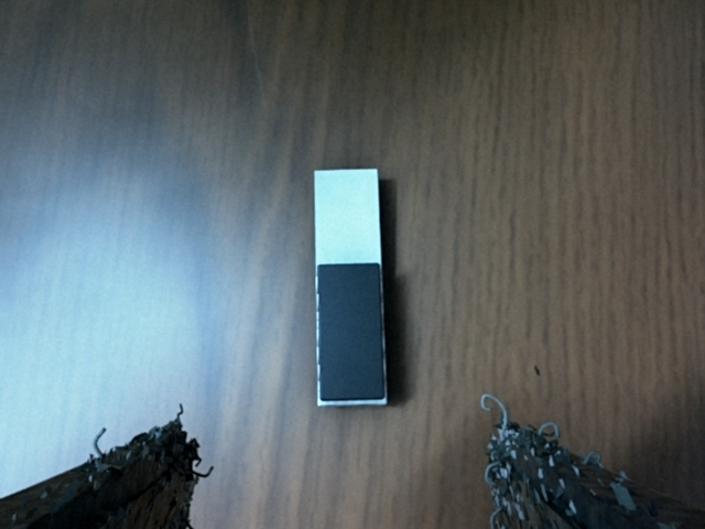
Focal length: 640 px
- Depth estimate for the spot at (630, 191), please. Give it in centimeters. No need to be exact. Number only.
= 18
- Say the depth of the small flat bar at (344, 278). Give it in centimeters. No need to be exact. Number only.
= 16
- distance from camera to the spot at (28, 479) in centimeters? No need to be exact. Number only.
= 16
